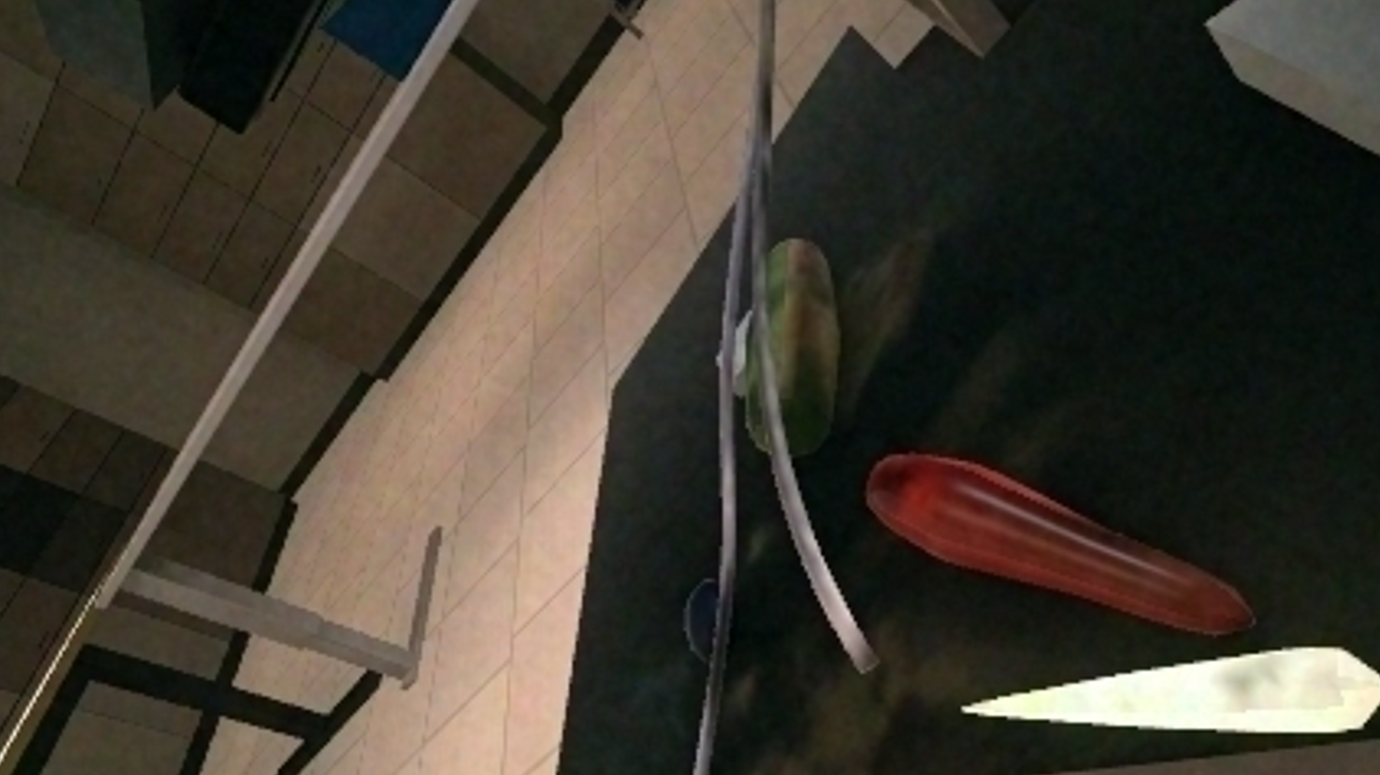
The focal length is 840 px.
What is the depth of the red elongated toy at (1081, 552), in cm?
28.1
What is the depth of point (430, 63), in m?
1.289
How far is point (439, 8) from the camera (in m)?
1.446
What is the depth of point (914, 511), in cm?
30.5
